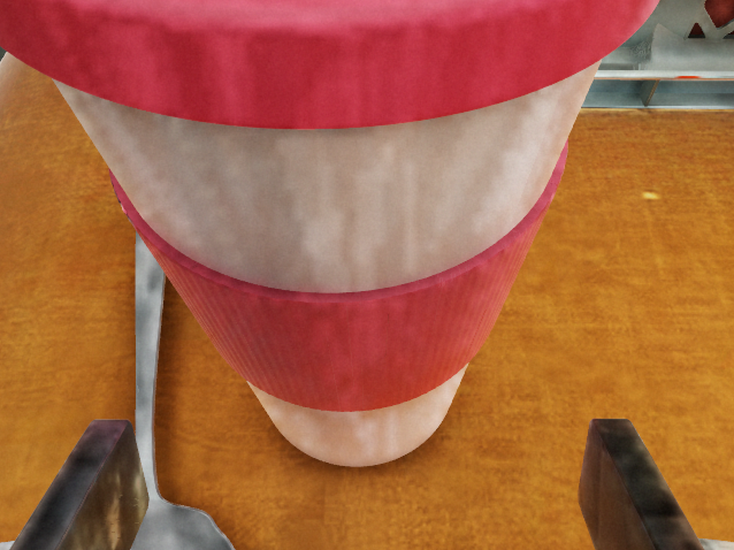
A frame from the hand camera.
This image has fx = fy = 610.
Q1. What distance separates the surface at (18, 300) from the camera? Use centimetres.
A1. From the lens, the surface at (18, 300) is about 24.2 centimeters away.

Q2. Identify whichever of the surface at (68, 268) and the surface at (293, 442) lies farther from the camera.
A2. Comparing the surface at (68, 268) with the surface at (293, 442), the object at greater depth is the surface at (68, 268).

Q3. Guess how far the surface at (420, 131) is from the lens. Use centimetres.
A3. From the look of it, the surface at (420, 131) is 6.6 centimeters from the camera.

Q4. Quick one: depth of the surface at (22, 113)? Use centimetres.
A4. The estimated depth of the surface at (22, 113) from the camera is 32.0 centimeters.

Q5. Can you tell me whether the surface at (524, 541) or the surface at (587, 197) is closer to the camera?
A5. The surface at (524, 541) and the surface at (587, 197) differ in depth, and the closer of them is the surface at (524, 541).

